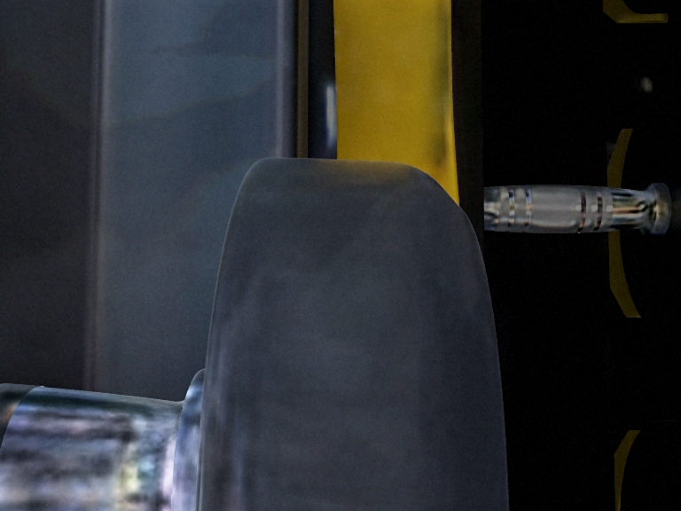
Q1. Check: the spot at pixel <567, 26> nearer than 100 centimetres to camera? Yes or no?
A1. Yes

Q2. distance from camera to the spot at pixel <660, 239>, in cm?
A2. About 52.3 centimetres

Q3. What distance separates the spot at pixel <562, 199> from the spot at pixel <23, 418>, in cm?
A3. About 43.6 centimetres

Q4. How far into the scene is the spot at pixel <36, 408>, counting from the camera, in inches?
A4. About 5.0 inches

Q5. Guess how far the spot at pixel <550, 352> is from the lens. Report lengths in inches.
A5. About 23.4 inches

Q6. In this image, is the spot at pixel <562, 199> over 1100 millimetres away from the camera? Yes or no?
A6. No

